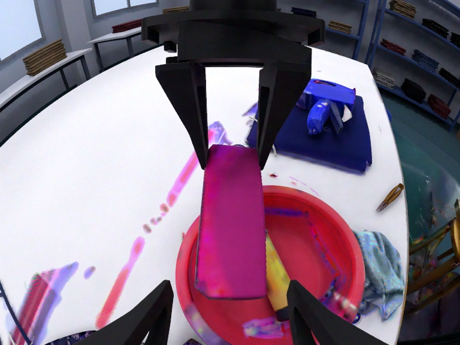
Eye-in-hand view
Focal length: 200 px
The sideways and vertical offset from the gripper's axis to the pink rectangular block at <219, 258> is 0.01 metres left and 0.02 metres up.
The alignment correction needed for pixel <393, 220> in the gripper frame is 0.26 metres right and 0.06 metres down.
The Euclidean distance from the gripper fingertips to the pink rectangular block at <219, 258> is 0.02 metres.
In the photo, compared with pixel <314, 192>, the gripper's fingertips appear lower.
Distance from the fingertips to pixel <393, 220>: 0.29 metres.
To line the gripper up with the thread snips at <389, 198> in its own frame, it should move 0.26 metres right and 0.03 metres down.
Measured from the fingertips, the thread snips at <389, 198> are 0.30 metres away.
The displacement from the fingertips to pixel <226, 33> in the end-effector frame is 0.00 metres left, 0.13 metres up and 0.03 metres forward.
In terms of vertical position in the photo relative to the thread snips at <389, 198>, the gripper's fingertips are further down.
